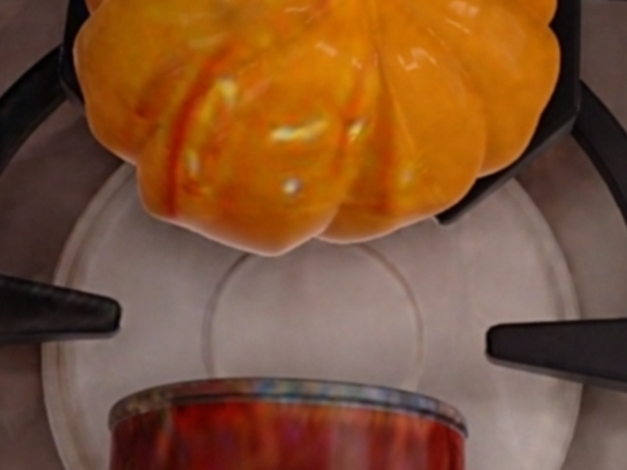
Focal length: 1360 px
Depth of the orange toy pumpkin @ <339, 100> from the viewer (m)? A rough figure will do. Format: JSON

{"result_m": 0.16}

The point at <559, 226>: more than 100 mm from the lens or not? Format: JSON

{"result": true}

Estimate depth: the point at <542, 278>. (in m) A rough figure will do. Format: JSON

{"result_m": 0.21}

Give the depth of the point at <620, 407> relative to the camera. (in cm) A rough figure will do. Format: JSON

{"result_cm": 21}

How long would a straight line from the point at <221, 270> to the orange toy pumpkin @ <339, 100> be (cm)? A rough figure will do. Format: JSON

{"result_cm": 5}

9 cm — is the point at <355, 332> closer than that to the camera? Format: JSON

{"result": false}

